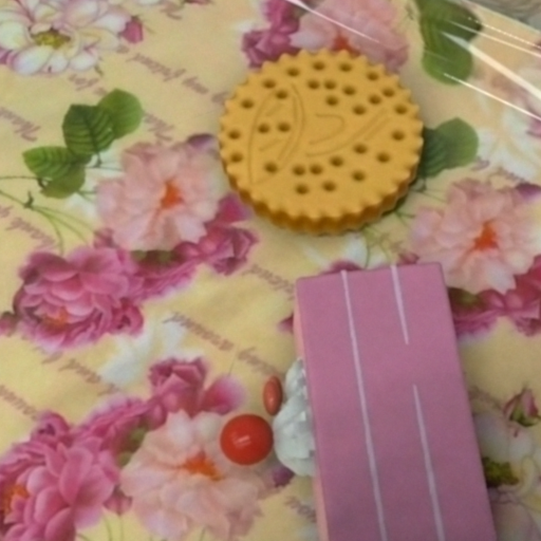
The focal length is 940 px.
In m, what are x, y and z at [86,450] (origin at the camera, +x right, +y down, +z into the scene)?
(-0.043, 0.042, 0.213)

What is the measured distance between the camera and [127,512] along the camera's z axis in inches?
8.10

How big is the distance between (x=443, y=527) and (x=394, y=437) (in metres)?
0.020

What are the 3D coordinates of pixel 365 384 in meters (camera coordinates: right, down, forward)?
(0.019, 0.023, 0.188)

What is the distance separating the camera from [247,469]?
209 mm

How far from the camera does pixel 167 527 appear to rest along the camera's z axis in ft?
0.669

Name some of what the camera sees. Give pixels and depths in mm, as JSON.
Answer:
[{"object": "round biscuit", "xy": [295, 141], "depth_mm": 238}, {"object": "pink striped cake", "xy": [351, 415], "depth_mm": 185}]

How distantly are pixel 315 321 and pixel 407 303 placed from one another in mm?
20

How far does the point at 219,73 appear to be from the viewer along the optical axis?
263 millimetres

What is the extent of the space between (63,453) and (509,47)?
153mm

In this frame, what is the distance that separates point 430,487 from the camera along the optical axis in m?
0.177

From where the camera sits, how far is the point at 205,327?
0.744ft

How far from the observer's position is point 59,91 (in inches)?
10.33

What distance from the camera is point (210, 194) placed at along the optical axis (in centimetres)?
24.4

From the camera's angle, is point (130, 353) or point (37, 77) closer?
point (130, 353)

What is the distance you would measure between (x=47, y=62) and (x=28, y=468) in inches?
4.62
